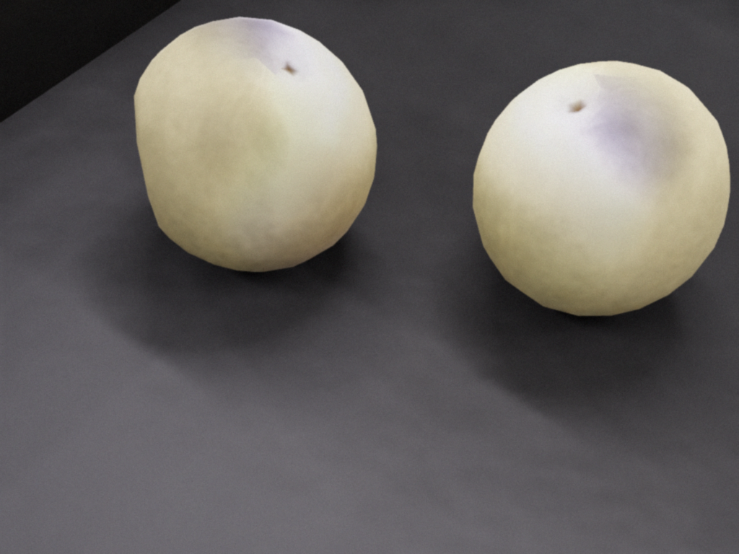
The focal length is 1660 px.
**Find the true width of the pale round fruit at (251, 130).**
about 8cm

**Depth estimate for the pale round fruit at (251, 130), please.**
about 52cm

